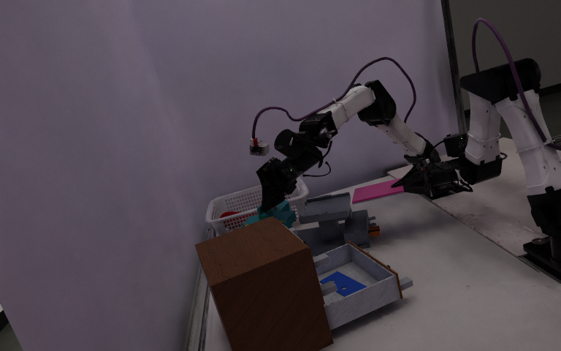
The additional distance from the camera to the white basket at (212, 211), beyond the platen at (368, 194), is 0.397m.
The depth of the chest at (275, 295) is 0.748m.
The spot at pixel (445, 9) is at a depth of 1.568m.
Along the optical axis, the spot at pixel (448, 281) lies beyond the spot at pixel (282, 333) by 0.134m.
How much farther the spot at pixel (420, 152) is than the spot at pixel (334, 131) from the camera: 0.279m.
